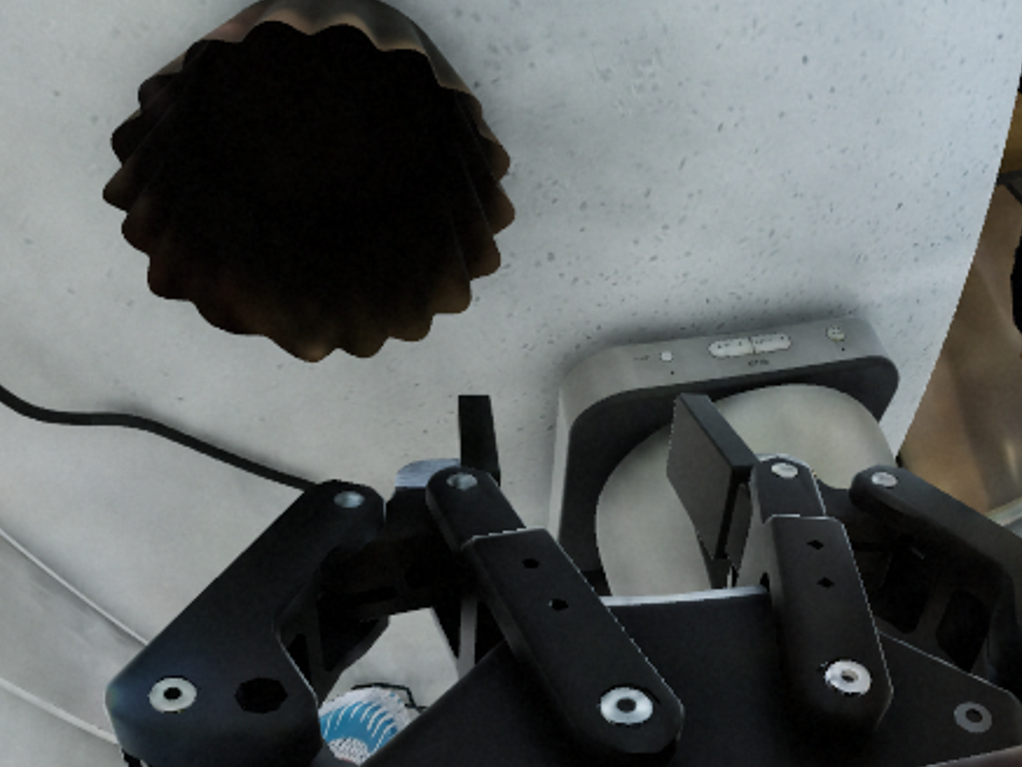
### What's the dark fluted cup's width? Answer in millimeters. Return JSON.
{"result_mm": 125}

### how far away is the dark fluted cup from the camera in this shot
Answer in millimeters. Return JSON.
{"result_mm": 280}

